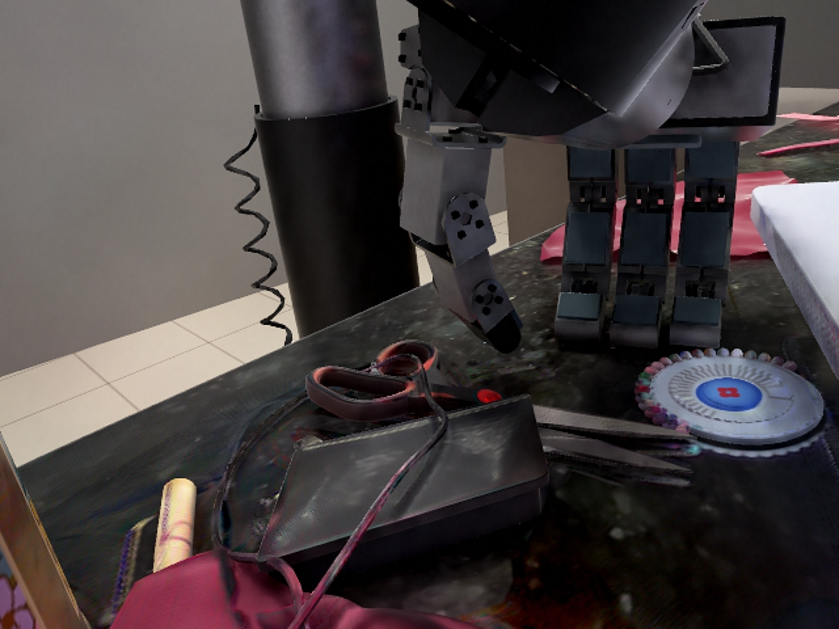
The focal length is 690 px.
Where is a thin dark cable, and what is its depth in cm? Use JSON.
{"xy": [328, 578], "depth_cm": 21.0}
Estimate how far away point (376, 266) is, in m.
0.76
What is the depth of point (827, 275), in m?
0.28
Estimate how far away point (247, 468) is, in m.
0.32
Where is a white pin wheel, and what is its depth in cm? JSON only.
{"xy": [699, 384], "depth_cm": 33.3}
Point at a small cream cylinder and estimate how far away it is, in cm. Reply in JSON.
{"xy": [184, 494], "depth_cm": 28.7}
